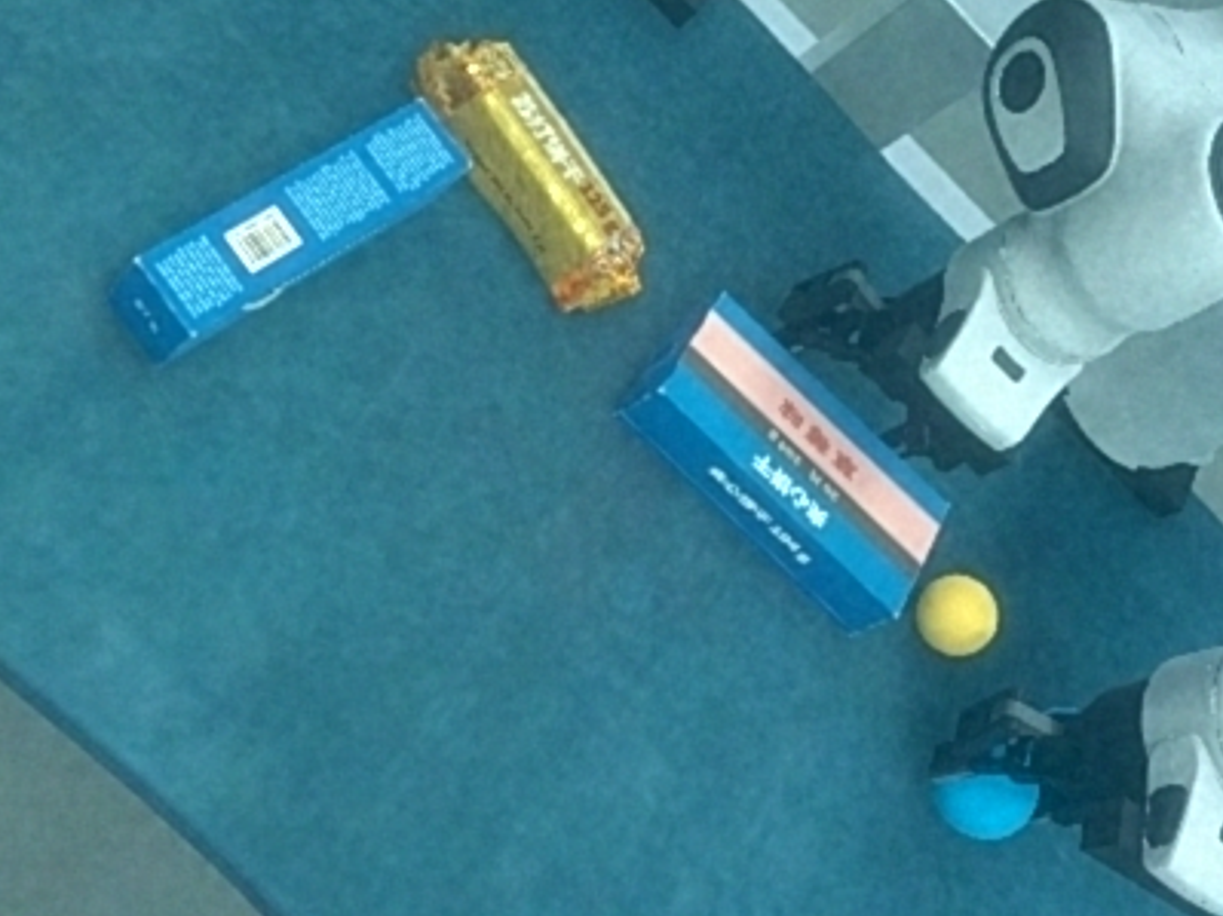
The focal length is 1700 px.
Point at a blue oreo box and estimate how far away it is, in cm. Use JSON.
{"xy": [246, 261], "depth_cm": 85.0}
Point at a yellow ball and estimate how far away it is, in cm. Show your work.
Pixel: (960, 605)
Opposite edges: (916, 615), (995, 615)
Apparent size = 995 − 916 = 79 px
Real size ≈ 4.8 cm
Distance from the camera = focal length × real size / apparent size = 1700 × 4.8 / 79 = 103.3 cm
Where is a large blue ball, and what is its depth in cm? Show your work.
Pixel: (979, 794)
Opposite edges: (938, 807), (1036, 807)
Apparent size = 1036 − 938 = 98 px
Real size ≈ 5.5 cm
Distance from the camera = focal length × real size / apparent size = 1700 × 5.5 / 98 = 95.4 cm
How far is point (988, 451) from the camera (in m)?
0.914
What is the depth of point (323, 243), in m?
0.878
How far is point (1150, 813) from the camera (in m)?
0.837
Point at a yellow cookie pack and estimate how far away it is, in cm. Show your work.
Pixel: (534, 163)
Opposite edges: (438, 37), (619, 296)
Apparent size = √((619 − 438)² + (296 − 37)²) = 316 px
Real size ≈ 18.1 cm
Distance from the camera = focal length × real size / apparent size = 1700 × 18.1 / 316 = 97.4 cm
